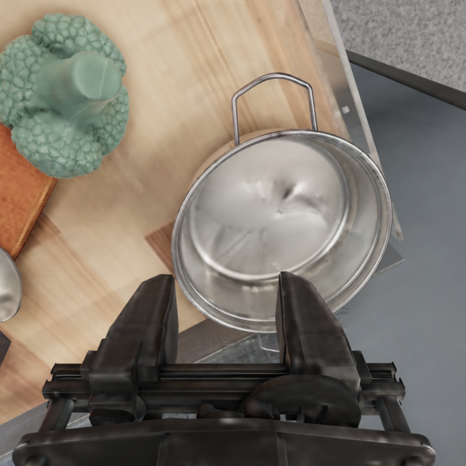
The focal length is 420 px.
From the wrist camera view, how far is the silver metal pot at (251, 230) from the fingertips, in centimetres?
It's 6.4 cm.

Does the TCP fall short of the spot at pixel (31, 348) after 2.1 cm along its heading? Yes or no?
Yes.

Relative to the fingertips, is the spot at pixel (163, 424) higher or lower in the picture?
The spot at pixel (163, 424) is lower in the picture.

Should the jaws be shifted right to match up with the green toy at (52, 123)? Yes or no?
No.

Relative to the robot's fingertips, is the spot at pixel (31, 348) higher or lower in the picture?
In the picture, the spot at pixel (31, 348) appears lower than the robot's fingertips.

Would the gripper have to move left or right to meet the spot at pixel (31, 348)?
Going by the photo, left.

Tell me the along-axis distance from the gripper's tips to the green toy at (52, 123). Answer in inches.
0.5 in ahead.

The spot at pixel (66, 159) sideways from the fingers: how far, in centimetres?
About 5.4 cm to the left.

